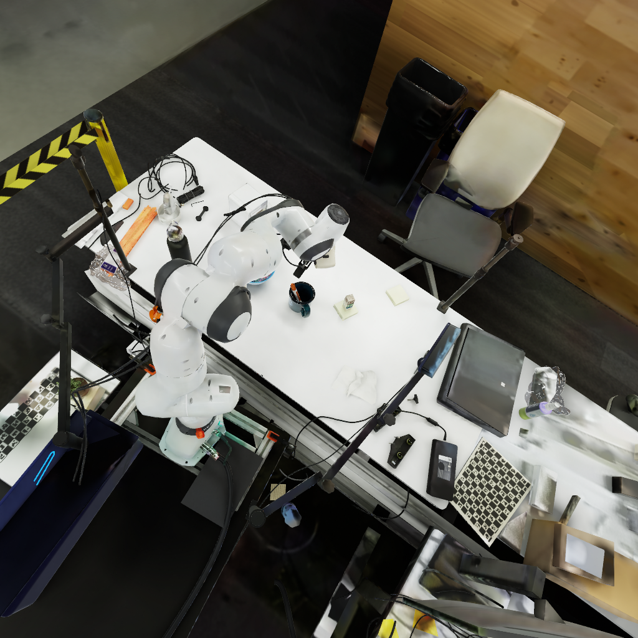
1. From the viewpoint of this shot, is the dark blue panel @ (7, 501) under 2 m away? Answer in JSON.
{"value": true}
2. From the viewpoint of this shot, is the small carton @ (587, 556) under 0.8 m away? Answer in JSON.
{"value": false}
3. From the viewpoint of this shot, is the black bin @ (434, 93) under 3 m away? Answer in JSON.
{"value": true}
4. From the viewpoint of this shot, is the chair @ (518, 142) under 4 m away? Answer in JSON.
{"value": true}
5. From the viewpoint of this shot, is the chequered board @ (483, 495) under 0.9 m away? Answer in JSON.
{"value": false}
6. From the viewpoint of this shot, is the black laptop @ (478, 378) under 0.7 m away? Answer in JSON.
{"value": false}
7. From the black bin @ (434, 93), how far is the chair @ (518, 142) (metres)? Answer in JSON.
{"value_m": 0.67}
